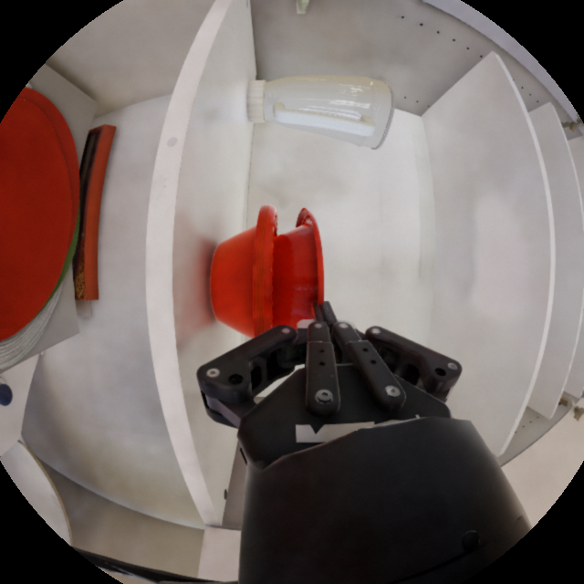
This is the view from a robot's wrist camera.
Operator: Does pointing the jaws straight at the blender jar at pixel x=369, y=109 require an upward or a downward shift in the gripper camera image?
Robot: In the picture, up.
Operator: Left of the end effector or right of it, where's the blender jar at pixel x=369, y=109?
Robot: I'd say right.
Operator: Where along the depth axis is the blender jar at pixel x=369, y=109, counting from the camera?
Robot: It's about 10.2 inches away.
